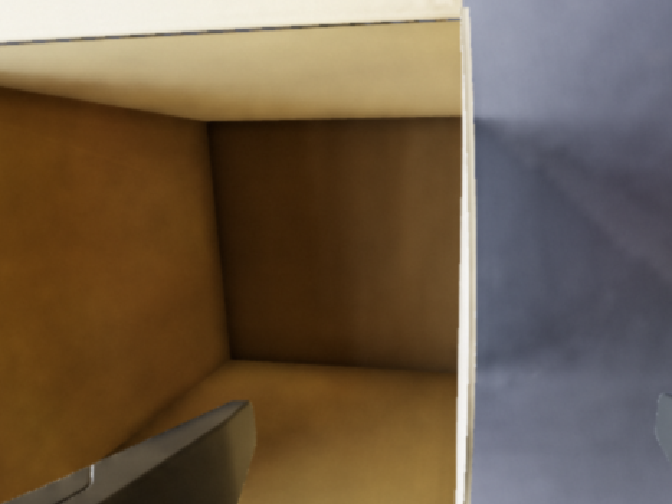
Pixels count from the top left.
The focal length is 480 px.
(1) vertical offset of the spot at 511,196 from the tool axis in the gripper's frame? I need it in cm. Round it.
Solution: The gripper's vertical error to the spot at 511,196, expressed in its own frame, is 4 cm up.
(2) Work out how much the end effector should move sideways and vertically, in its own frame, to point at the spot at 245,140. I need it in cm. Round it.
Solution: It's 9 cm to the left and 7 cm up.
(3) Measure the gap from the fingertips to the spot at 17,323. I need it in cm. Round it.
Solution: Something like 15 cm.
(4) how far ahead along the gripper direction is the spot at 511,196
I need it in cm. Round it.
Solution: I'd say 15 cm.
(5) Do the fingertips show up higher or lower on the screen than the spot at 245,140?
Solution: In the photo, the fingertips appear lower than the spot at 245,140.
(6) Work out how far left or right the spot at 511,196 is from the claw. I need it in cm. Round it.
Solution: That's 4 cm to the right.
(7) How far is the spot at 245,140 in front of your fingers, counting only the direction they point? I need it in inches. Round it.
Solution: About 7 in, forward only.
